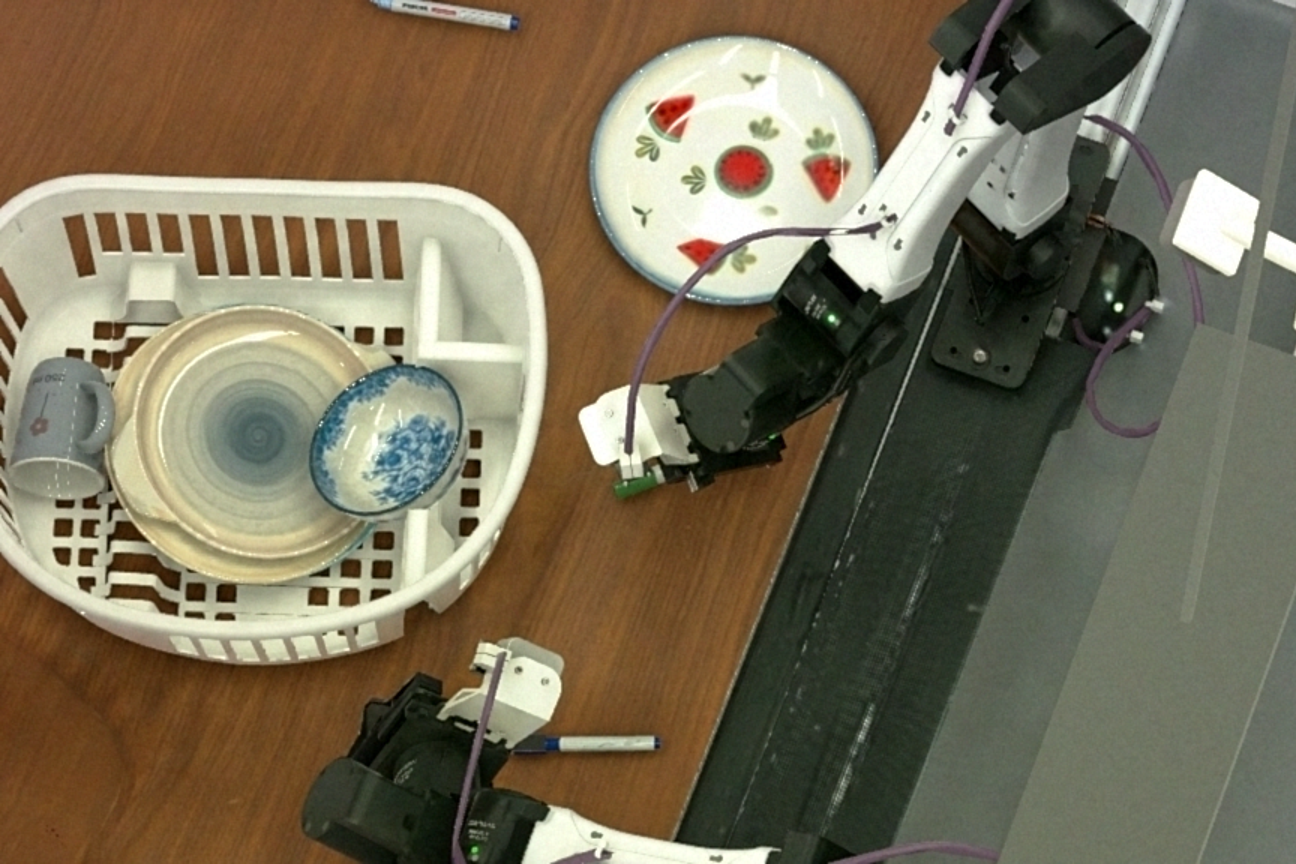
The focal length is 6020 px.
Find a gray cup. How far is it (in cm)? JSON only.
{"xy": [62, 467], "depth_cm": 428.1}
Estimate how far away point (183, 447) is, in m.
4.24
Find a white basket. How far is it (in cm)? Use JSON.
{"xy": [483, 320], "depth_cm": 431.5}
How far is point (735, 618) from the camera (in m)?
4.25
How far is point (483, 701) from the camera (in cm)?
394.8
